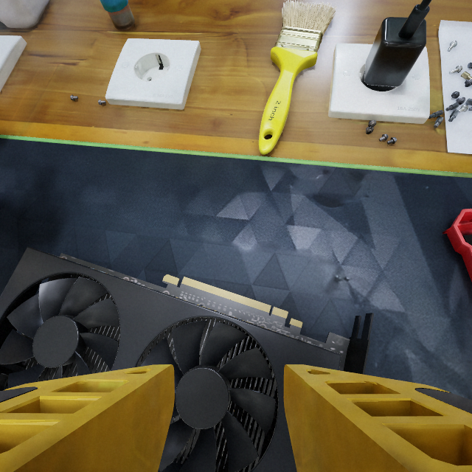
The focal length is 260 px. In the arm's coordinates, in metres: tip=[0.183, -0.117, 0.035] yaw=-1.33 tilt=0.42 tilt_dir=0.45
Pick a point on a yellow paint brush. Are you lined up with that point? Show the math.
Yellow paint brush: pixel (293, 51)
Spot straight below the gripper: (244, 352)
Offset right in the image ≈ 0.050 m
Offset up in the image ≈ 0.274 m
Image right, in the arm's axes = (cos(yaw), sin(yaw)) = (cos(-1.33), sin(-1.33)) = (0.238, -0.971)
Image up, in the arm's axes = (-sin(yaw), cos(yaw)) = (0.971, 0.238)
Move = offset right · image right + offset up · image up = 0.050 · (0.238, -0.971) + 0.274 · (0.971, 0.238) = (0.278, 0.017) m
Target = tip + move = (0.183, -0.117) + (0.278, 0.017) = (0.461, -0.100) m
Length of the move = √(0.278² + 0.017²) = 0.279 m
Lined up (within 0.02 m)? 0.279 ≥ 0.02, so no
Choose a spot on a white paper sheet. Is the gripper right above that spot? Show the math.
White paper sheet: pixel (458, 139)
Spot straight below the gripper: (244, 352)
Offset right in the image ≈ 0.183 m
Offset up in the image ≈ 0.168 m
Image right, in the arm's axes = (cos(yaw), sin(yaw)) = (cos(-1.33), sin(-1.33)) = (0.238, -0.971)
Image up, in the arm's axes = (-sin(yaw), cos(yaw)) = (0.971, 0.238)
Move = offset right · image right + offset up · image up = 0.183 · (0.238, -0.971) + 0.168 · (0.971, 0.238) = (0.207, -0.138) m
Target = tip + move = (0.183, -0.117) + (0.207, -0.138) = (0.390, -0.255) m
Length of the move = √(0.207² + (-0.138)²) = 0.249 m
Lined up (within 0.02 m)? 0.249 ≥ 0.02, so no
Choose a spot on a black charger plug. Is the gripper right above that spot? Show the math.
Black charger plug: pixel (400, 51)
Spot straight below the gripper: (244, 352)
Offset right in the image ≈ 0.125 m
Offset up in the image ≈ 0.219 m
Image right, in the arm's axes = (cos(yaw), sin(yaw)) = (cos(-1.33), sin(-1.33)) = (0.238, -0.971)
Image up, in the arm's axes = (-sin(yaw), cos(yaw)) = (0.971, 0.238)
Move = offset right · image right + offset up · image up = 0.125 · (0.238, -0.971) + 0.219 · (0.971, 0.238) = (0.242, -0.069) m
Target = tip + move = (0.183, -0.117) + (0.242, -0.069) = (0.425, -0.186) m
Length of the move = √(0.242² + (-0.069)²) = 0.252 m
Lined up (within 0.02 m)? 0.252 ≥ 0.02, so no
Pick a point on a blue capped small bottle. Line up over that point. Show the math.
Blue capped small bottle: pixel (117, 18)
Spot straight below the gripper: (244, 352)
Offset right in the image ≈ -0.144 m
Offset up in the image ≈ 0.349 m
Image right, in the arm's axes = (cos(yaw), sin(yaw)) = (cos(-1.33), sin(-1.33)) = (0.238, -0.971)
Image up, in the arm's axes = (-sin(yaw), cos(yaw)) = (0.971, 0.238)
Move = offset right · image right + offset up · image up = -0.144 · (0.238, -0.971) + 0.349 · (0.971, 0.238) = (0.305, 0.223) m
Target = tip + move = (0.183, -0.117) + (0.305, 0.223) = (0.488, 0.106) m
Length of the move = √(0.305² + 0.223²) = 0.378 m
Lined up before moving (within 0.02 m)? 0.378 ≥ 0.02, so no
